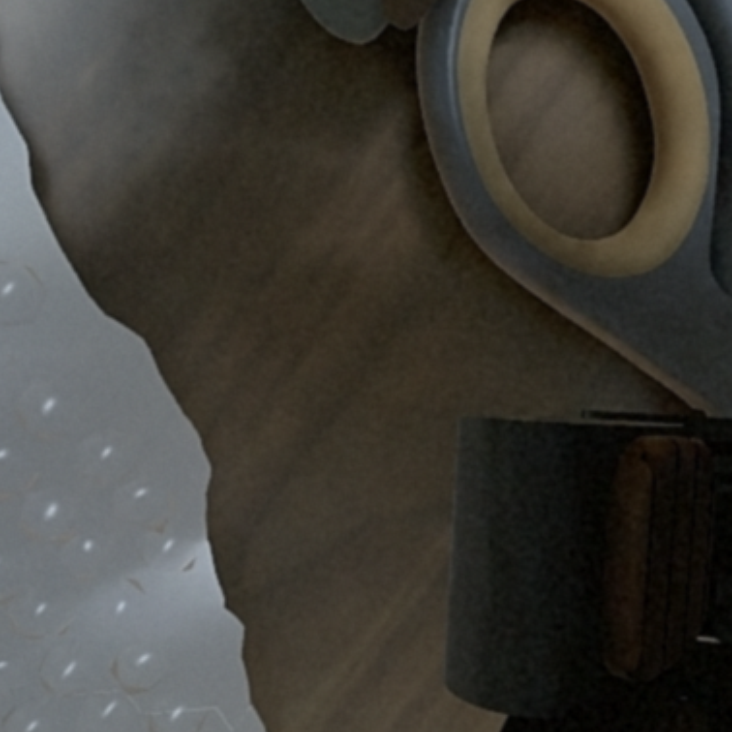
### How far into the scene is the surface at x=477, y=498, counting from the camera? Roughly is fine.
0.05 m

### Checking: how far is the scissors located at x=696, y=256 from my camera right now? Roughly is fine.
0.10 m

### how far apart the surface at x=76, y=26 and the scissors located at x=696, y=256
Roughly is fine.
0.09 m

### Straight-line distance, the surface at x=380, y=295 to the surface at x=384, y=479? Roughly is fine.
0.03 m

### From the camera's point of view, is the surface at x=380, y=295 more than 0.09 m away?
Yes

### What's the z-distance of the surface at x=384, y=479 from the camera? Roughly is fine.
0.12 m

